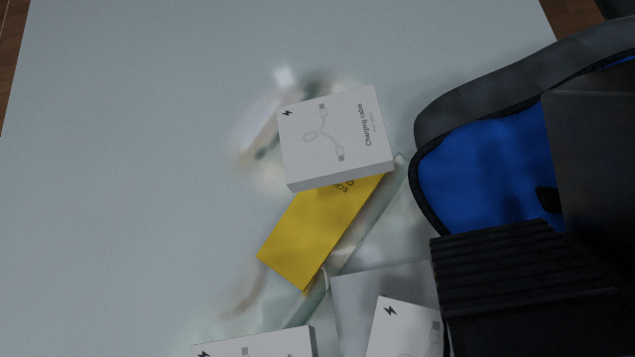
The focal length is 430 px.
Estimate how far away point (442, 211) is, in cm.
27.7
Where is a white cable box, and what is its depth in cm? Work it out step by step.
Location: (357, 136)
Opposite edges: (281, 152), (384, 126)
Apparent size = sqrt((384 - 281)**2 + (152 - 126)**2) = 106 px
True size ~ 7.9 cm
Depth = focal length * true size / apparent size = 430 * 7.9 / 106 = 32.0 cm
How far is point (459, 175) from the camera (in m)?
0.280
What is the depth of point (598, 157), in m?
0.112
